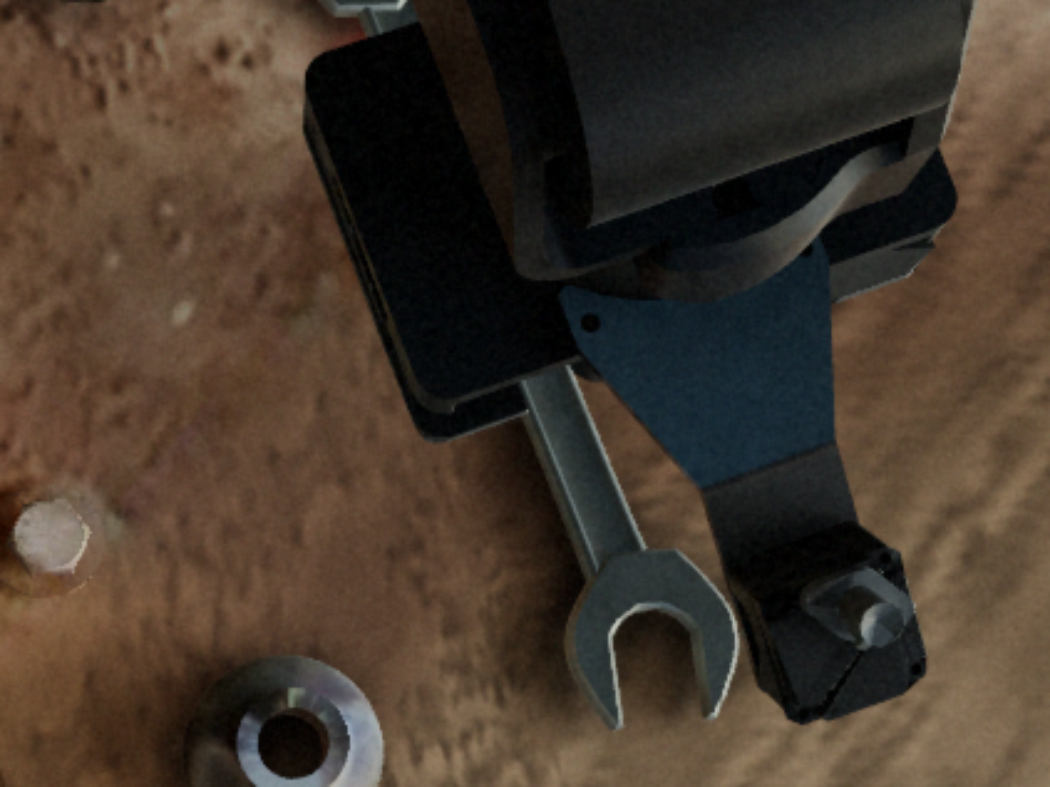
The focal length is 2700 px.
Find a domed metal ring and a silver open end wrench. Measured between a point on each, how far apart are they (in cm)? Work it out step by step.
Domed metal ring: at (224, 708), depth ≈ 56.9 cm
Silver open end wrench: at (552, 398), depth ≈ 61.4 cm
Offset across the image ≈ 9.3 cm
Depth offset = 61.4 - 56.9 = 4.5 cm
Total distance = √(offset across the image² + depth offset²) = √(9.3² + 4.5²) = 10.3 cm
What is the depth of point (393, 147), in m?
0.465
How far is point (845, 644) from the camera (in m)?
0.452
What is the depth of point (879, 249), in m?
0.478
